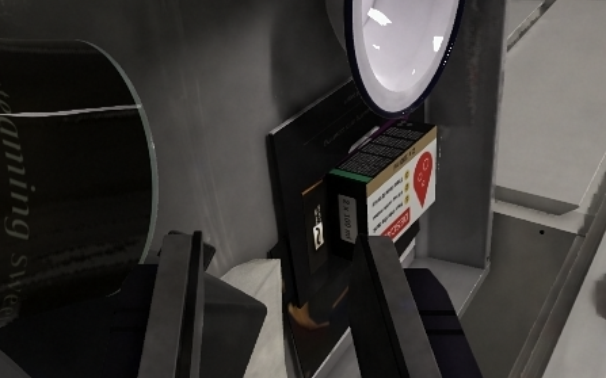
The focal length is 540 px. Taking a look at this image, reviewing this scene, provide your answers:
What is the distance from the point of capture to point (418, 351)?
0.262ft

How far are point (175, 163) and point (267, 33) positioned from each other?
9.8 cm

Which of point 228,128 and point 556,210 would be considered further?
point 556,210

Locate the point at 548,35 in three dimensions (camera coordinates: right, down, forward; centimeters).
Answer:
(37.6, -24.0, 88.1)

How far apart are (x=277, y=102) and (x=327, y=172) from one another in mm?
78

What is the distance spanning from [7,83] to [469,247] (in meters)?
0.527

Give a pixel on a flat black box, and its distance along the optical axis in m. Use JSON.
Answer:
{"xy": [296, 153], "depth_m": 0.357}

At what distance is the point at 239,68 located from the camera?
300 mm

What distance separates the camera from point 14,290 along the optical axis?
0.128 metres

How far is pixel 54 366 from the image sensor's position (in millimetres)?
188

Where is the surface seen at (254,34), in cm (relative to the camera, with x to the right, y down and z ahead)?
(-2.9, -8.9, 30.3)

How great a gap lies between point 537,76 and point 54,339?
738mm

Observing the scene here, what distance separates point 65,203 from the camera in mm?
131

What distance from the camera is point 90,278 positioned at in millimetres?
149

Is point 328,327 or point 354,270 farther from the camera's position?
point 328,327

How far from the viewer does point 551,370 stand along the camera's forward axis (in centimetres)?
39.7

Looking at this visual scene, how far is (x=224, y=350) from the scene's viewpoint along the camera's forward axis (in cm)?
22.3

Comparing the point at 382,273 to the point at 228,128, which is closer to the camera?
the point at 382,273
